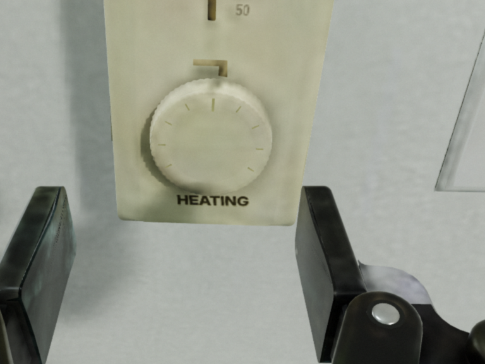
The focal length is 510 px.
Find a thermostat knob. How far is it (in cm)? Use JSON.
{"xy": [203, 131], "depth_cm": 16.5}
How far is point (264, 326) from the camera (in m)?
0.287
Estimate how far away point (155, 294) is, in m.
0.275
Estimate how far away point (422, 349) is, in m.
0.086
